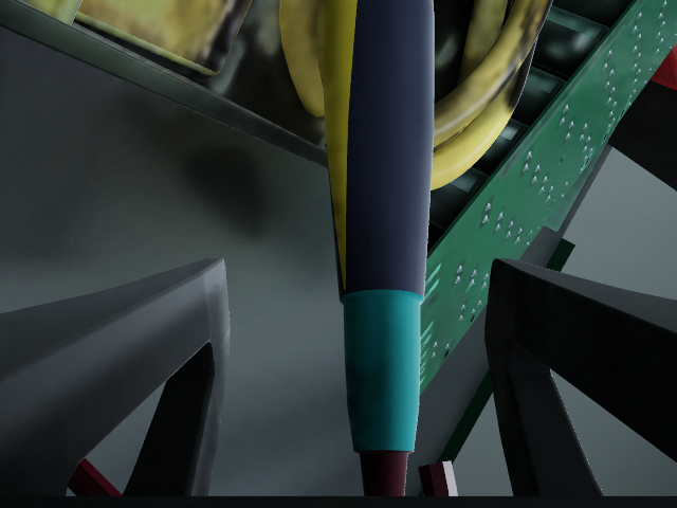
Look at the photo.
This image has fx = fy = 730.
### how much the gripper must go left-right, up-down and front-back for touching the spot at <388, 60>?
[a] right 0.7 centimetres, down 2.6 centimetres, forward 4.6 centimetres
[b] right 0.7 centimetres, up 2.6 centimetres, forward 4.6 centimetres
[b] right 0.7 centimetres, up 2.6 centimetres, forward 4.6 centimetres

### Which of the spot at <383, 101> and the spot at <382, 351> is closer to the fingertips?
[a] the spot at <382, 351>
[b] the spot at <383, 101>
[a] the spot at <382, 351>

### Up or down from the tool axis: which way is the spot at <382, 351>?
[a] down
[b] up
[a] down

